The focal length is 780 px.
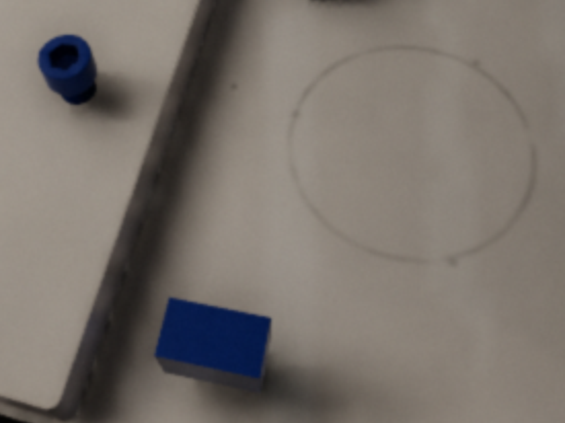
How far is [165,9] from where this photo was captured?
20.1 centimetres

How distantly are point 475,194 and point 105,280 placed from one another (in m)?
0.092

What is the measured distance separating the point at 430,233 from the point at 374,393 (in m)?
0.041

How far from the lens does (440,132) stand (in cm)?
20.4

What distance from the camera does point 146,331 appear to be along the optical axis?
182 mm

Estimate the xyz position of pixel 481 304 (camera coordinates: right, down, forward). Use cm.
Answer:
(4.5, 2.1, 18.7)

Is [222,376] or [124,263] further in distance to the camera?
[124,263]

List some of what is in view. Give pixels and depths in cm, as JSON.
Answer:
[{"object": "blue peg", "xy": [241, 354], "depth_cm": 15.4}, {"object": "small blue fastener", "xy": [62, 77], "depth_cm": 17.5}]

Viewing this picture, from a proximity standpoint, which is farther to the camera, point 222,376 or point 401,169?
point 401,169

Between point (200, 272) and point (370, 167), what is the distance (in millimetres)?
50

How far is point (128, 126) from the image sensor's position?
187 millimetres

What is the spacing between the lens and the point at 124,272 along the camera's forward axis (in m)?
0.187

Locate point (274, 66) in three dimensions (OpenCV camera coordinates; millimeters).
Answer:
(-2, -39, 210)

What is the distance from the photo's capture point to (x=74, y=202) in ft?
0.588

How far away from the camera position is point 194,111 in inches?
8.06

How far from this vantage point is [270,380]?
0.179m

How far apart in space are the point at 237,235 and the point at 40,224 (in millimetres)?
47
